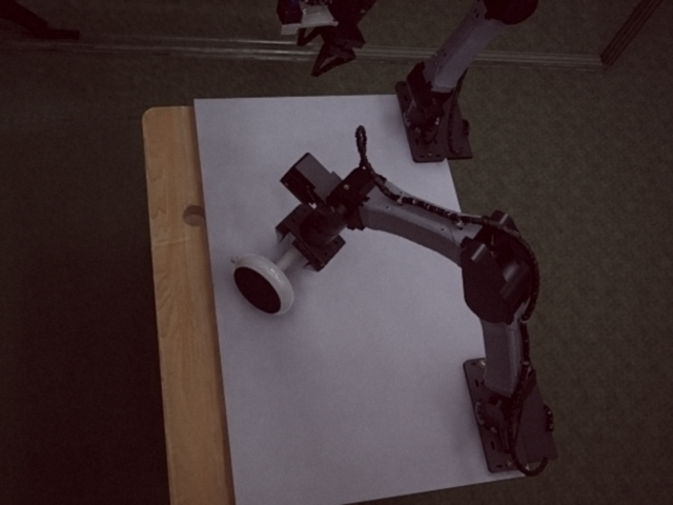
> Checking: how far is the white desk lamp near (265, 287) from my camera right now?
The white desk lamp near (265, 287) sits about 1.23m away.
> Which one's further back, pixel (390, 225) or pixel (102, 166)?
Pixel (102, 166).
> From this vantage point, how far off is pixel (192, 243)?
1.36m.
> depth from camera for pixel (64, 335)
Approximately 1.80m.
